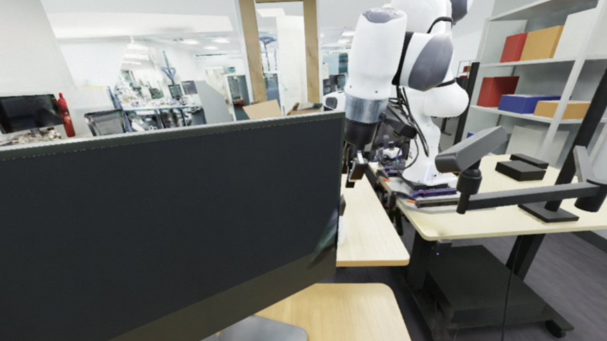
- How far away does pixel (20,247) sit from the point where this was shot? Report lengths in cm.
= 20
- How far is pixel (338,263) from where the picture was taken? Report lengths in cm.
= 60
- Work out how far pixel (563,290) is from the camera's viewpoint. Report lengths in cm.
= 132
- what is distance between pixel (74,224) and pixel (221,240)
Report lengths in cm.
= 14
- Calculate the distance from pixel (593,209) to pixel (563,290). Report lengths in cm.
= 159
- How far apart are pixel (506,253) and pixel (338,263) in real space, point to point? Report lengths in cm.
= 183
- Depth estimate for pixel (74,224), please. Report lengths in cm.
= 21
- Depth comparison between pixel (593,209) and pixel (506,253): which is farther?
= pixel (506,253)
